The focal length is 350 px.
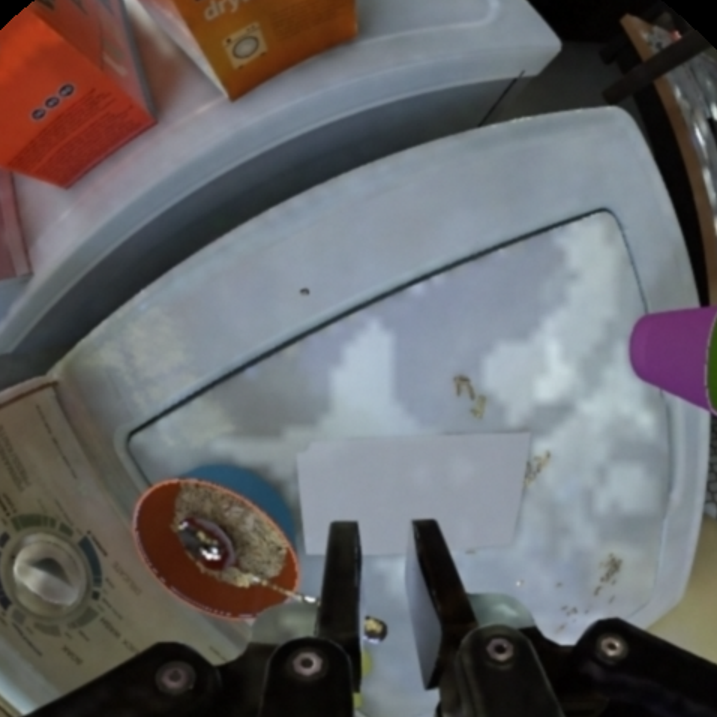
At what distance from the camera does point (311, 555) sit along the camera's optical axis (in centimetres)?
23.9

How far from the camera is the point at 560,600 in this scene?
0.258 metres

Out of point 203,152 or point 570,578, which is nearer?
point 203,152

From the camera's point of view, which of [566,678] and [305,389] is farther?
[305,389]

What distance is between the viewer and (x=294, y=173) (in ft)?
1.032

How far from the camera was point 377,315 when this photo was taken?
0.222 metres

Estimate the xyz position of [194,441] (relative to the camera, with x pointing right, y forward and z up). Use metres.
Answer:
(-0.119, 0.228, -0.058)

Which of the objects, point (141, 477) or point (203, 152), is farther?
point (141, 477)

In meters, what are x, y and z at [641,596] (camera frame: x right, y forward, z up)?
(0.389, 0.280, -0.301)

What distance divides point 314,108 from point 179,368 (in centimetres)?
21.3

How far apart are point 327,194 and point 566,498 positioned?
11.51 inches

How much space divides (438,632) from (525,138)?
0.946 feet

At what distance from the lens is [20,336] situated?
247 millimetres

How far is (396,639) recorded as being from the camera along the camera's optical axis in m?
0.255

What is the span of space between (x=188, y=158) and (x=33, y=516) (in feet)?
0.897

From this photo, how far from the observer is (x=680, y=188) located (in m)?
0.342

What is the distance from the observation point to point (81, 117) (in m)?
0.141
